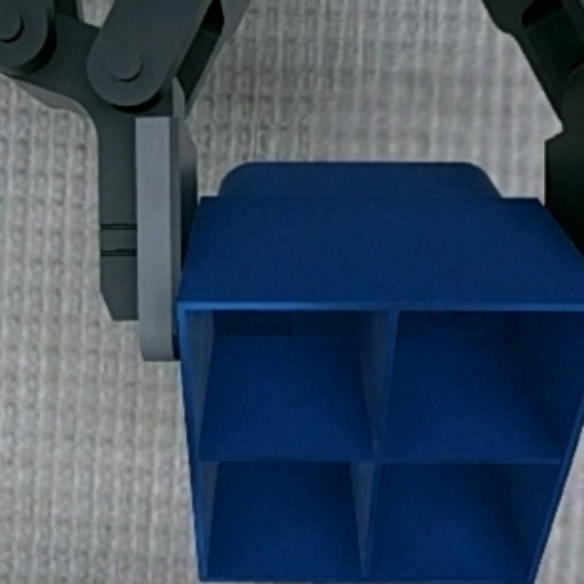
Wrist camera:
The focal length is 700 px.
Along the camera's viewing axis, point [168, 541] is 0.281 m out.
Of the two, point [155, 505] and the blue brick seen at [326, 313], the one nearest the camera is the blue brick seen at [326, 313].
The z-distance from the camera to point [172, 326] is 0.106 m.
